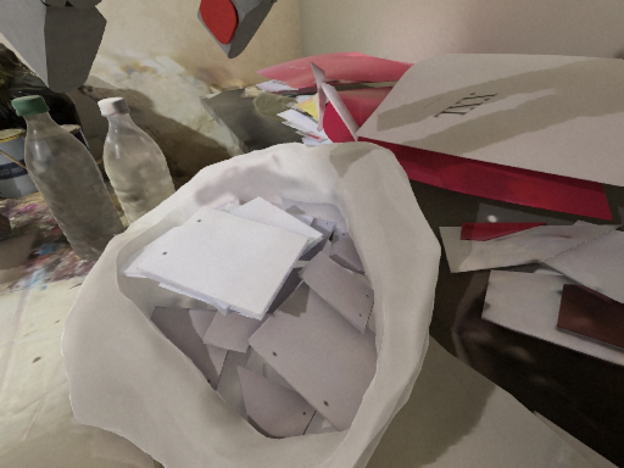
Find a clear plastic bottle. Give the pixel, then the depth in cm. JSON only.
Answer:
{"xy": [96, 212], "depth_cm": 43.8}

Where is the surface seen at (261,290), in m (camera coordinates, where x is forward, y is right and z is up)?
(0.244, -0.038, -0.043)

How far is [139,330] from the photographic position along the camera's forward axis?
270 millimetres

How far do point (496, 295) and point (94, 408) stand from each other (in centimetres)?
31.9

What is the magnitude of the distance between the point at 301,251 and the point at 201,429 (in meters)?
0.15

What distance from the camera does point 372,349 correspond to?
0.24 m

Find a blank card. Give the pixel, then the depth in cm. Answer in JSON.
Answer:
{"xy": [360, 301], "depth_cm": 24.7}

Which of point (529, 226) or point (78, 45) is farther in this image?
point (529, 226)

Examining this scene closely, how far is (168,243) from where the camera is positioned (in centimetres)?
28.0

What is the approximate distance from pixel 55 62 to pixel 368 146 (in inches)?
8.32

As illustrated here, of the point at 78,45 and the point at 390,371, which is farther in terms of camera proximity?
the point at 390,371

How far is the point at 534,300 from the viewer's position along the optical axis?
0.784 feet

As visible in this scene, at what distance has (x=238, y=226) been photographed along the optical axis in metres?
0.30

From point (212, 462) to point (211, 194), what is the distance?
298 mm

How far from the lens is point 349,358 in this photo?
0.784 feet

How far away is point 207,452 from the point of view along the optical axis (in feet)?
0.70

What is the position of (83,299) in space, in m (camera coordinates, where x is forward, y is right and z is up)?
(0.311, -0.218, -0.062)

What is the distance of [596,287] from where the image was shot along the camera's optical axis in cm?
23.3

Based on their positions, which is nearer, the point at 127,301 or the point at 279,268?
the point at 279,268
